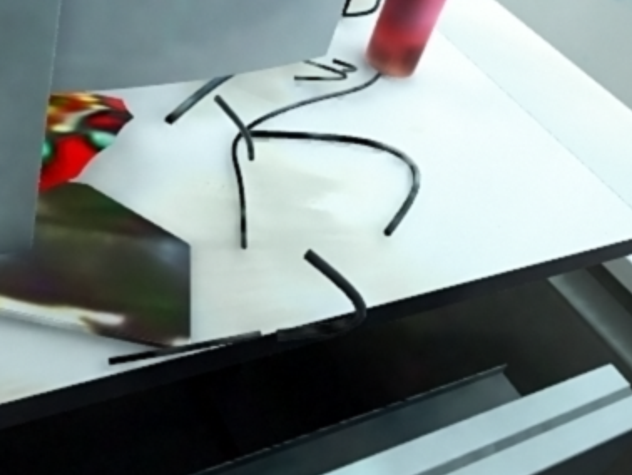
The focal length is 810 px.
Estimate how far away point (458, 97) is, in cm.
92.4
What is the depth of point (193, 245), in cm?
63.9
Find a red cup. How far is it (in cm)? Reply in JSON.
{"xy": [398, 54], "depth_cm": 90.1}
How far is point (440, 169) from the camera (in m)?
0.804
